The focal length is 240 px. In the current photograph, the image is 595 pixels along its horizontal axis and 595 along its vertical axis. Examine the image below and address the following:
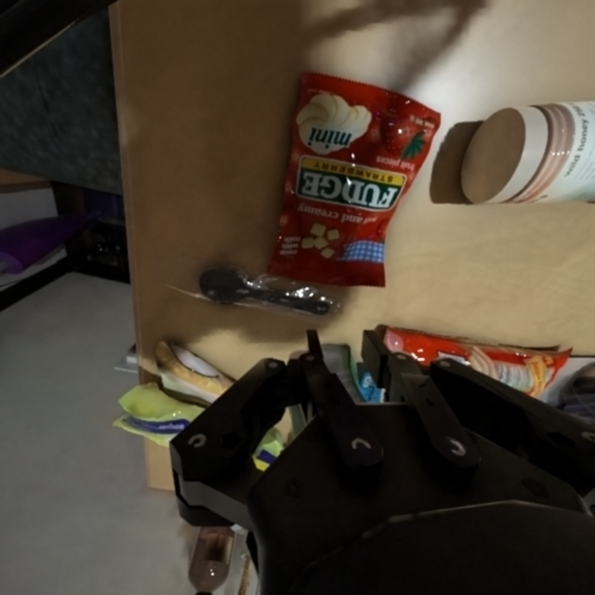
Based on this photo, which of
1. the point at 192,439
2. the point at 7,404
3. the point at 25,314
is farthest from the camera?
the point at 25,314

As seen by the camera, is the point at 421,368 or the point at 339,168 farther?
the point at 339,168

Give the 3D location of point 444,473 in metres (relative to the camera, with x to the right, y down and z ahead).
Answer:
(0.038, 0.046, 0.062)

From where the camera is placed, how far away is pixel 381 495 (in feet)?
0.19

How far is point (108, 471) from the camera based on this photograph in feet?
1.55

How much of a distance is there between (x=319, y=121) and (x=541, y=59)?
0.15 meters

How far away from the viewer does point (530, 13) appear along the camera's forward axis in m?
0.15

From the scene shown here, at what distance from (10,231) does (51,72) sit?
0.54 metres

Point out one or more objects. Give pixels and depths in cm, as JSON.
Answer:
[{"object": "black plastic spoon", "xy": [212, 286], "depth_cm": 22.9}, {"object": "red wrapper", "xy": [349, 208], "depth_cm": 17.9}]

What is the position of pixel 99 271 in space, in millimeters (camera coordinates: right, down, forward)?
(-824, -107, 1003)

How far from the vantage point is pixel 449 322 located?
10.39 inches

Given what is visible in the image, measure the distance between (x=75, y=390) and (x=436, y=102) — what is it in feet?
2.77

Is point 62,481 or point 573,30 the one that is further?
point 62,481

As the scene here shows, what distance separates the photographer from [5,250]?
62.0cm

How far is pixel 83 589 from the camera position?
35.3cm

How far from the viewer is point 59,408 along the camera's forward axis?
21.38 inches

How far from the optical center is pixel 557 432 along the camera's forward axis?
7.5 cm

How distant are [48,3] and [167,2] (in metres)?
0.16
